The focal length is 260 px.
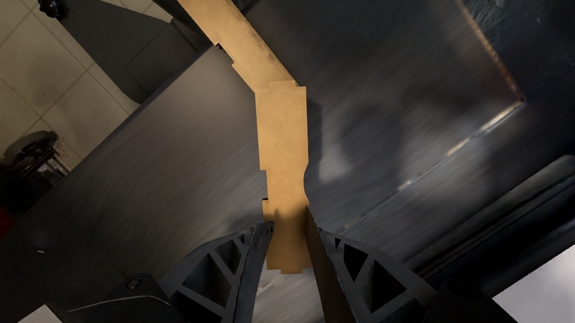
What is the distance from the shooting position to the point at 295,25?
6.25 inches

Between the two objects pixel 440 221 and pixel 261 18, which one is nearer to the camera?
pixel 261 18

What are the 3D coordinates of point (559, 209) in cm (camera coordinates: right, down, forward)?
(16.5, 2.8, 17.2)

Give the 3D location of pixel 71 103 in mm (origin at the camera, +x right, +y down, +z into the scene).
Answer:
(-776, -210, 872)

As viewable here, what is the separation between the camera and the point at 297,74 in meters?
0.166

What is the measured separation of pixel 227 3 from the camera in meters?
0.140

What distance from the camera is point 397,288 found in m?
0.071

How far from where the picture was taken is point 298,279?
20.2 cm

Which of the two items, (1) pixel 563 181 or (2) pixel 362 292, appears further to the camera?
(1) pixel 563 181

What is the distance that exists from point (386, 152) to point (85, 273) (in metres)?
0.241

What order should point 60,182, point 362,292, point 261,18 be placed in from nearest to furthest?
point 362,292, point 261,18, point 60,182

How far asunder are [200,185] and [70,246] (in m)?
0.112

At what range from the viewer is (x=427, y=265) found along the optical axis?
18.4 cm

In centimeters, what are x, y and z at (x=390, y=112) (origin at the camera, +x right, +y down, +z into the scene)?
(6.6, -3.3, 17.4)

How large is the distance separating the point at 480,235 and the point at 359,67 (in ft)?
0.434

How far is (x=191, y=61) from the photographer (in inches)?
6.35

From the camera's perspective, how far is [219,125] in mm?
171

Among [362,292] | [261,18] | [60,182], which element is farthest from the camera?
[60,182]

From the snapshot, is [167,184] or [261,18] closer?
[261,18]

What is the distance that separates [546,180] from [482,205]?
0.038m

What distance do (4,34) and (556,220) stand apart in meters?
1.383

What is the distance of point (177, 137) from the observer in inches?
6.78

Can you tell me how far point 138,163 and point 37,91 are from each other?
1.071 m
